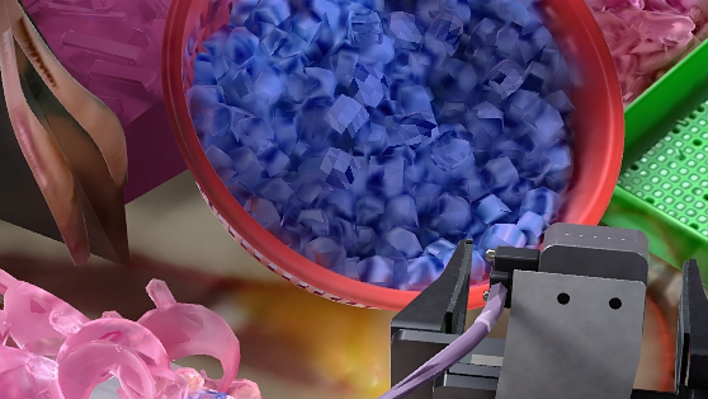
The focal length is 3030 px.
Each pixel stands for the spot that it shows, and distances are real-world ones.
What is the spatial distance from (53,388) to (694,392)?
0.936ft

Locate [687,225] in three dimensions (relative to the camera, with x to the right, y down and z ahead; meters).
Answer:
(0.163, 0.013, 1.482)

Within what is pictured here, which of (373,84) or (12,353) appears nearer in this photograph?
(12,353)

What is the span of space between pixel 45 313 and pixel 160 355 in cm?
5.5

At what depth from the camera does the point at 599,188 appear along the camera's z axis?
1.458 m

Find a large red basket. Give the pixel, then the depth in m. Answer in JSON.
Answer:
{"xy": [182, 12], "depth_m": 1.429}

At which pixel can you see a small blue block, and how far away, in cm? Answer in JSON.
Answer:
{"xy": [344, 109], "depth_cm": 145.3}

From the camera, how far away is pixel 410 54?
58.52 inches

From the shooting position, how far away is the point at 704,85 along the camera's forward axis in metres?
1.592

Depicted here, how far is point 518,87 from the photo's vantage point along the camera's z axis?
4.900 ft

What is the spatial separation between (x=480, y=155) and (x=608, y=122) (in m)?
0.065

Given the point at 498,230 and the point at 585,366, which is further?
the point at 498,230

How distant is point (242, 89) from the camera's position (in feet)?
4.804

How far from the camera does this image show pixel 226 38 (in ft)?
4.839

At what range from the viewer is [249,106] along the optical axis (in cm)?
146.8

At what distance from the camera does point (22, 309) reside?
4.433 feet

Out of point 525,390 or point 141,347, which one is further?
point 141,347

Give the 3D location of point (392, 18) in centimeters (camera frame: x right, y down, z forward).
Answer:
(1.9, -8.9, 148.6)

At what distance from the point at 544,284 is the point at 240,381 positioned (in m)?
0.249
